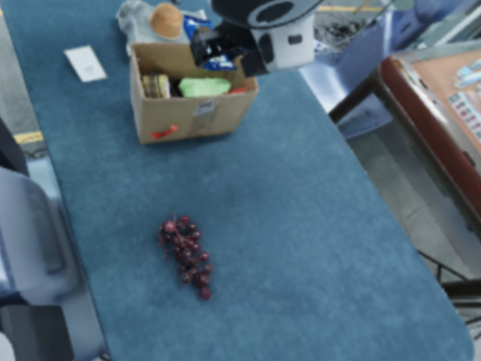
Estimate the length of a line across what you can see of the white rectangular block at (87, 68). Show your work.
Real size: about 8.1 cm
Opposite edges: (76, 48), (94, 80)
Size in the image = sqrt((94 - 76)^2 + (80 - 48)^2) = 37 px
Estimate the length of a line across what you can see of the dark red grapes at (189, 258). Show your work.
Real size: about 15.2 cm
Opposite edges: (173, 222), (208, 299)
Size in the image = sqrt((208 - 173)^2 + (299 - 222)^2) = 85 px
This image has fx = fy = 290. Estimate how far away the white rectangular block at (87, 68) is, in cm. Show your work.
Depth = focal length * real size / size in the image = 290 * 8.1 / 37 = 63.5 cm
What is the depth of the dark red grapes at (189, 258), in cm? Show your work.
Depth = focal length * real size / size in the image = 290 * 15.2 / 85 = 51.9 cm
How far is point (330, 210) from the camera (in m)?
0.710
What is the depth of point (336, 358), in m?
0.560
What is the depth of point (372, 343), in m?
0.598
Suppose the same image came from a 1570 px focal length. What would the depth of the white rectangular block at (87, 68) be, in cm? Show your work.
Depth = focal length * real size / size in the image = 1570 * 8.1 / 37 = 343.7 cm
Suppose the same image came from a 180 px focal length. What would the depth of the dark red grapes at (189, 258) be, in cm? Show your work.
Depth = focal length * real size / size in the image = 180 * 15.2 / 85 = 32.2 cm
